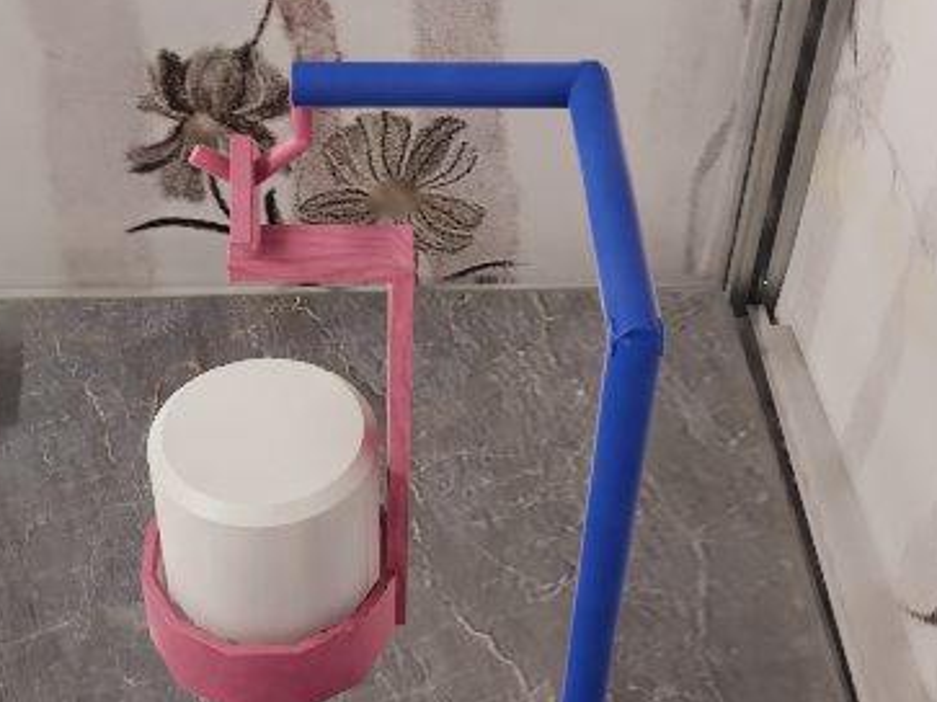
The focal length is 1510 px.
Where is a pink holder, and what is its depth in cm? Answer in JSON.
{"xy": [339, 254], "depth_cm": 37.3}
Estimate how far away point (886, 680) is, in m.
0.657
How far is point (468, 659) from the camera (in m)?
0.638
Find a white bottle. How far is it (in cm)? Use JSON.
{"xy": [231, 458], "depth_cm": 41.0}
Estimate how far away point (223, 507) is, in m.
0.398
